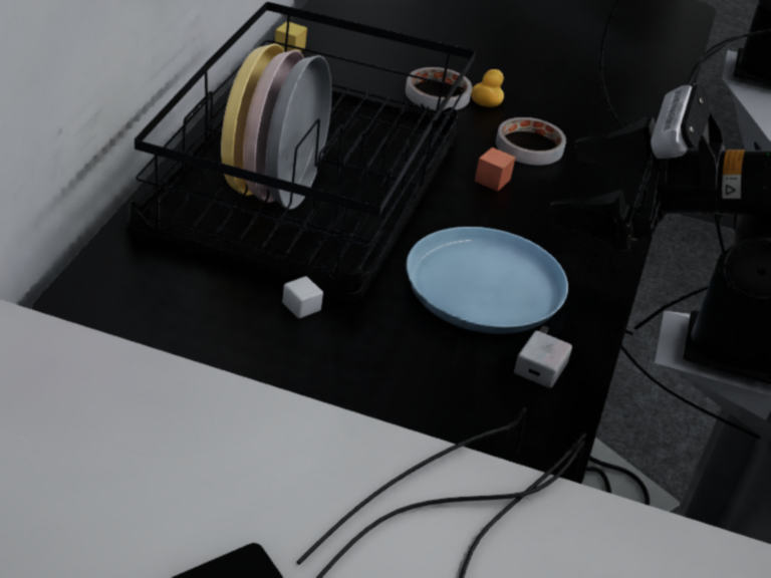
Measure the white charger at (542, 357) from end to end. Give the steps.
Real size ≈ 4.7 cm
Edge pixels: (524, 346), (562, 371)
Size in the image = √((562 - 524)² + (371 - 346)²) = 45 px
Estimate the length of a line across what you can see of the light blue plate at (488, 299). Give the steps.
Real size ≈ 18.3 cm
Edge pixels: (406, 260), (565, 300)
Size in the image = √((565 - 406)² + (300 - 260)²) = 164 px
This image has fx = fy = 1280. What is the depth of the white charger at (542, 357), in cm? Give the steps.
Distance = focal length · real size / size in the image = 1280 · 4.7 / 45 = 133.7 cm
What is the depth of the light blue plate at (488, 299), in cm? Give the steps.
Distance = focal length · real size / size in the image = 1280 · 18.3 / 164 = 142.8 cm
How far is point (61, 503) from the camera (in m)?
1.06
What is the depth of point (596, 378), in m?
1.36
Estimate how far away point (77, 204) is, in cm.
156.9
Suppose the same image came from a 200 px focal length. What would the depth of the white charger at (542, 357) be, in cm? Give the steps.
Distance = focal length · real size / size in the image = 200 · 4.7 / 45 = 20.9 cm
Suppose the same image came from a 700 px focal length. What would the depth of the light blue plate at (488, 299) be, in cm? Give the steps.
Distance = focal length · real size / size in the image = 700 · 18.3 / 164 = 78.1 cm
